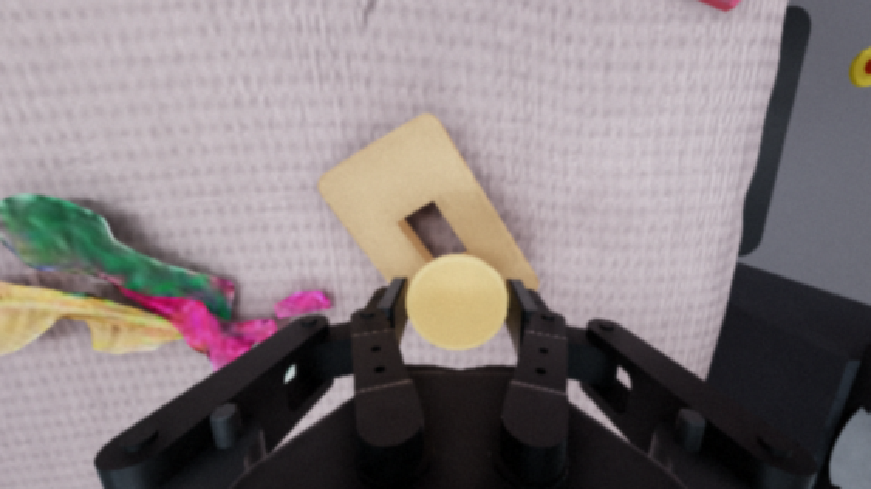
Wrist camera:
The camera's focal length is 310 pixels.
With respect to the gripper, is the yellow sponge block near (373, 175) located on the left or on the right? left
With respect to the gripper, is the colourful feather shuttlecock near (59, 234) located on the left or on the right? left
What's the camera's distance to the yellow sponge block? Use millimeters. 158 millimeters
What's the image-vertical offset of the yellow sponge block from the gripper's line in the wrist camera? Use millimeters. 59 millimeters up
